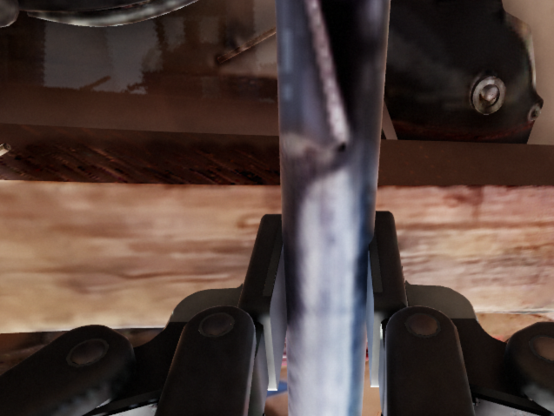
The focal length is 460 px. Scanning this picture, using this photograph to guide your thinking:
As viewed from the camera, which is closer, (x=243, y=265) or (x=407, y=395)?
(x=407, y=395)

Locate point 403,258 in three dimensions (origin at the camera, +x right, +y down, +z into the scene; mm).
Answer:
(60, 24, 211)

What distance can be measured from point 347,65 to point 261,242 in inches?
1.75

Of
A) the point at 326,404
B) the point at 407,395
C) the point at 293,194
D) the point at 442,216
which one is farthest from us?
the point at 442,216

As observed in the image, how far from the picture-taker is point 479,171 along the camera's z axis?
200mm

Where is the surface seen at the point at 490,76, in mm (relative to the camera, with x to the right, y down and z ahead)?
(101, -63, 205)

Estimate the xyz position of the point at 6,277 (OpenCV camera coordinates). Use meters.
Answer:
(-0.101, 0.026, 0.191)

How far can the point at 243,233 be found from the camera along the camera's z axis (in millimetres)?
188

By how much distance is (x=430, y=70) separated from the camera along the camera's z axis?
203mm

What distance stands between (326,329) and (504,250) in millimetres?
155

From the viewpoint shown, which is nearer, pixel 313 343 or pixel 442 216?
pixel 313 343

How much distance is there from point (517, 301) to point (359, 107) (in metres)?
0.218

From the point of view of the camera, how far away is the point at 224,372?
6.9 cm

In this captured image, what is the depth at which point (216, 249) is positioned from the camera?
0.631ft

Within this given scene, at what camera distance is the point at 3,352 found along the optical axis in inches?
10.35

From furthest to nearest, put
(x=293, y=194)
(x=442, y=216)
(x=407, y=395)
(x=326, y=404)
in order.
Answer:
(x=442, y=216)
(x=326, y=404)
(x=293, y=194)
(x=407, y=395)

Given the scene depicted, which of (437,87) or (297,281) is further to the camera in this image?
(437,87)

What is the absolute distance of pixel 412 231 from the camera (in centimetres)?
20.1

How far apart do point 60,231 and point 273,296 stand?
11.6 cm

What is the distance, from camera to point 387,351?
7.1cm

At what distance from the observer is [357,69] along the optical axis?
7.7 cm

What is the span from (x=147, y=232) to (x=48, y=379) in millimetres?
112

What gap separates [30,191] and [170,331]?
4.12 inches
